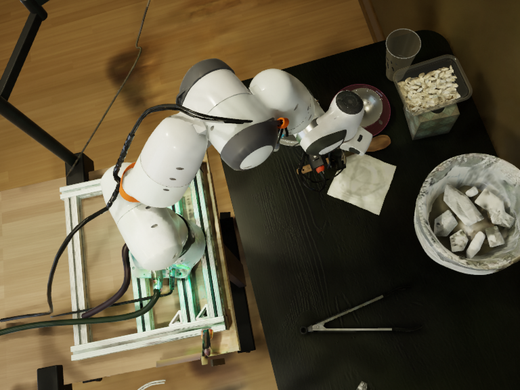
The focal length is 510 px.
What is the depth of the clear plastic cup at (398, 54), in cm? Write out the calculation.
Real span ≈ 8.7 cm
Opposite edges: (385, 54), (415, 55)
Span in the image = √((415 − 385)² + (55 − 54)²) = 30 px
Distance from the camera = focal length × real span ÷ span in the image = 510 × 8.7 ÷ 30 = 147.9 cm
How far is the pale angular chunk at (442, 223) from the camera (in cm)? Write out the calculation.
Real span ≈ 4.7 cm
Opposite edges: (438, 216), (449, 232)
Span in the image = √((449 − 438)² + (232 − 216)²) = 19 px
Distance from the camera = focal length × real span ÷ span in the image = 510 × 4.7 ÷ 19 = 126.2 cm
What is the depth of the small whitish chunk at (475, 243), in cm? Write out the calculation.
Real span ≈ 7.2 cm
Opposite edges: (468, 258), (482, 232)
Span in the image = √((482 − 468)² + (258 − 232)²) = 30 px
Distance from the camera = focal length × real span ÷ span in the image = 510 × 7.2 ÷ 30 = 122.4 cm
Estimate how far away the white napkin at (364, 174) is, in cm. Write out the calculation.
Real span ≈ 16.0 cm
Opposite edges: (352, 204), (371, 157)
Span in the image = √((371 − 352)² + (204 − 157)²) = 51 px
Distance from the camera = focal length × real span ÷ span in the image = 510 × 16.0 ÷ 51 = 160.0 cm
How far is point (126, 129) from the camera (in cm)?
245.8
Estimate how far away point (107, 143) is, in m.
2.448
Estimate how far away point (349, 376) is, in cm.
137.8
